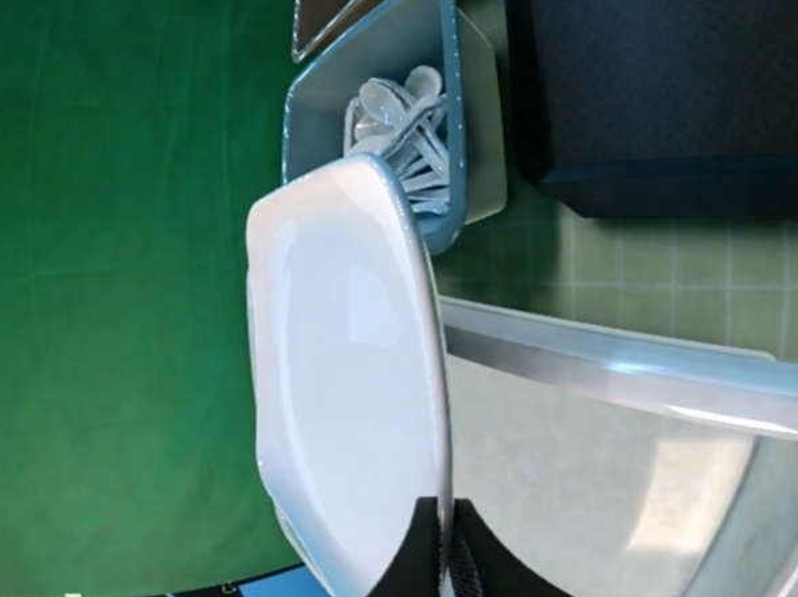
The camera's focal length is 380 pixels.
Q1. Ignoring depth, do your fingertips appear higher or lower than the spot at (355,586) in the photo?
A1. higher

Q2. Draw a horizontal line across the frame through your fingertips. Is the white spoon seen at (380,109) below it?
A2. no

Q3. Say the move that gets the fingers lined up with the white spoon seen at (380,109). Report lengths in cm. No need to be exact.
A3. left by 4, then up by 22

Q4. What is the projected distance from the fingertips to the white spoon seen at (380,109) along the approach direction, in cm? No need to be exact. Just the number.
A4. 33

